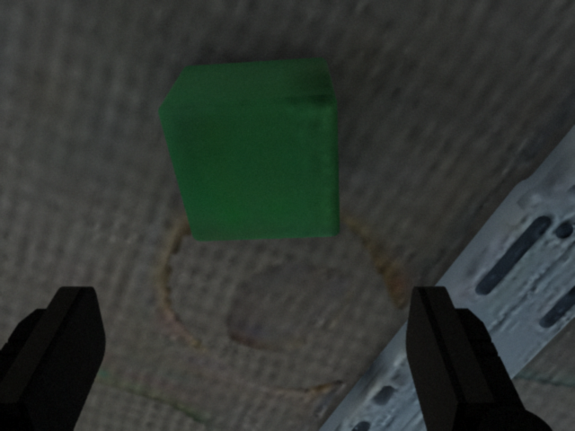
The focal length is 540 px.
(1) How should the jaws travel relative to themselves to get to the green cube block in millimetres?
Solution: right by 7 mm, up by 19 mm and forward by 57 mm
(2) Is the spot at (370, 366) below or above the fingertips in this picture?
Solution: below
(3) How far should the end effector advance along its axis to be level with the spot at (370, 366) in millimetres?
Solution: 110 mm
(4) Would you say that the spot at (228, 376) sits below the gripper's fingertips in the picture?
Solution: yes
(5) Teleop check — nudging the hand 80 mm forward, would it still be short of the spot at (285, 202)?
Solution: no
